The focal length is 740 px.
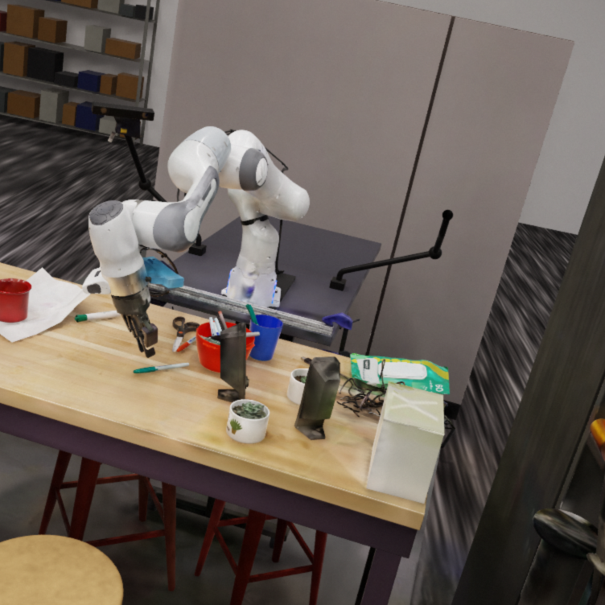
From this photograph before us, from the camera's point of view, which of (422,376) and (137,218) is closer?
(137,218)

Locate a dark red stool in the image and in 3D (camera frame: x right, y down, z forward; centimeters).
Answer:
[243, 574], at (-17.3, 79.2, 216.5)

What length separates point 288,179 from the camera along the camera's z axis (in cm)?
210.1

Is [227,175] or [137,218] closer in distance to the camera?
[137,218]

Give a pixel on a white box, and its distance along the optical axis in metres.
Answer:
[408,471], 1.376 metres

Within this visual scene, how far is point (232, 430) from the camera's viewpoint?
146.9cm

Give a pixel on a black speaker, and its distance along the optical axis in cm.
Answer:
(321, 397), 148.3 cm

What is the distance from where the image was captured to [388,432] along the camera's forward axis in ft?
4.45

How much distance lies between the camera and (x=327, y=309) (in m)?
2.37

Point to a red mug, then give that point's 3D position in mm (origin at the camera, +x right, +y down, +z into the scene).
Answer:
[7,306], at (-690, 8, 1736)

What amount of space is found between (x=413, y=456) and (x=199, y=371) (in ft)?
1.91

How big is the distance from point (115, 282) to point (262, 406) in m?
0.39

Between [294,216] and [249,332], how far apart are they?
492mm

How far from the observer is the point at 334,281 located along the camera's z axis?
2548 millimetres

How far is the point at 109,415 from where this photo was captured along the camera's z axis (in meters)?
1.47

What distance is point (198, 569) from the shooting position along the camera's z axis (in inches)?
96.56

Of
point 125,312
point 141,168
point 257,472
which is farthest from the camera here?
point 141,168

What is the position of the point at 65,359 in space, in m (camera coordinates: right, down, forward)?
(-0.528, 0.126, 1.652)

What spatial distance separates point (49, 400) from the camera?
148.4 centimetres

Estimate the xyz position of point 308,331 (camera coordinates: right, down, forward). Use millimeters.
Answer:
(18, 84, 2178)

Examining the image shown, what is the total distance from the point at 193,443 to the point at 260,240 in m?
0.87
